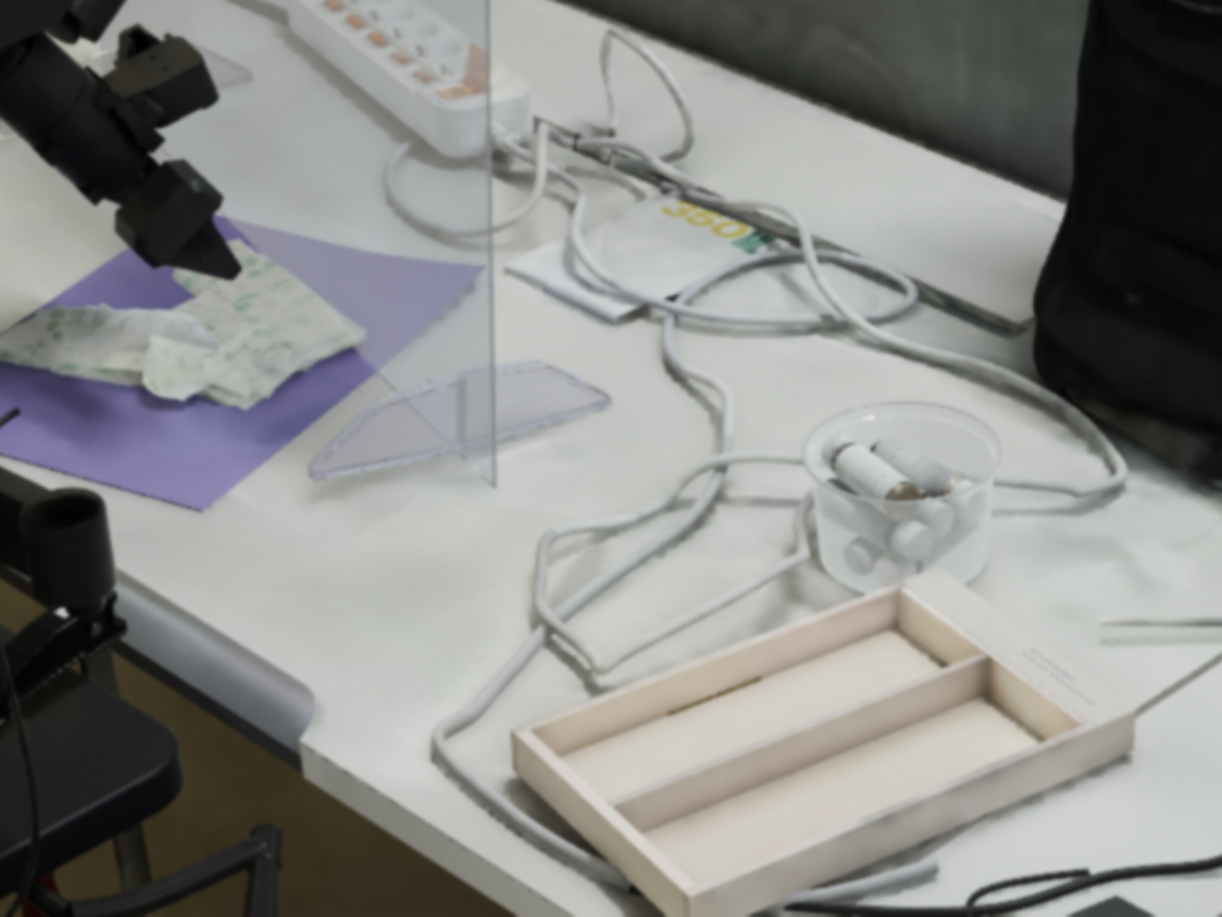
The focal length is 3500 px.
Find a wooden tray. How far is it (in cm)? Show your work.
Position in the image: (842, 776)
Edge pixels: (585, 839), (1062, 657)
Size in pixels = sqrt((1062 - 585)^2 + (839 - 657)^2) = 511 px
True size ≈ 28.5 cm
Depth = focal length * true size / size in pixels = 3500 * 28.5 / 511 = 195.2 cm
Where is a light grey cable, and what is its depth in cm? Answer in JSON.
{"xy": [749, 319], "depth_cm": 228.9}
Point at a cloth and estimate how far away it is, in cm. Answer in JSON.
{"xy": [257, 352], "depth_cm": 226.7}
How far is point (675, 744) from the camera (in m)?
1.890
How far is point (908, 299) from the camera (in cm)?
231.7
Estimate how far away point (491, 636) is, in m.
1.996
